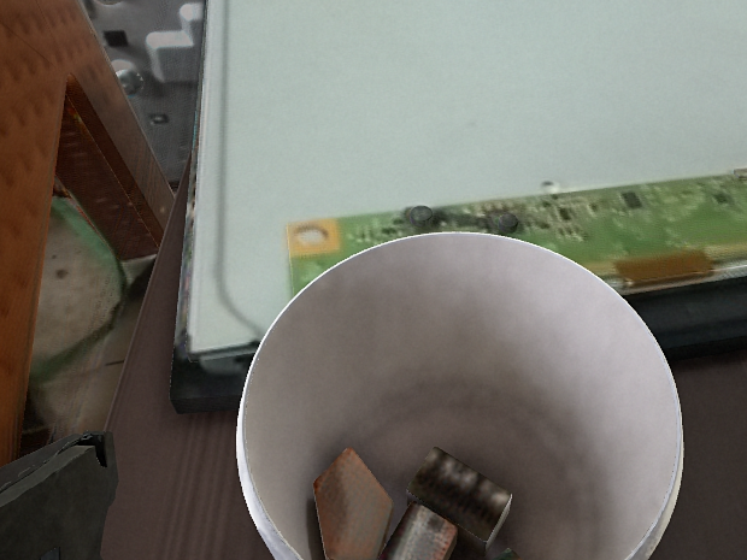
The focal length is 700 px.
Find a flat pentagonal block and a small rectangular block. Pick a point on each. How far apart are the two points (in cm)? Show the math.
Flat pentagonal block: at (339, 491), depth ≈ 15.4 cm
Small rectangular block: at (425, 530), depth ≈ 14.5 cm
Difference in the image plane ≈ 2.0 cm
Depth difference = 15.4 − 14.5 = 0.9 cm
Total distance = √(difference in the image plane² + depth difference²) = √(2.0² + 0.9²) = 2.2 cm
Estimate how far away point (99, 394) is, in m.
0.56
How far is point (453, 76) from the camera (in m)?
0.27
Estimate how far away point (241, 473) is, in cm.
11.6
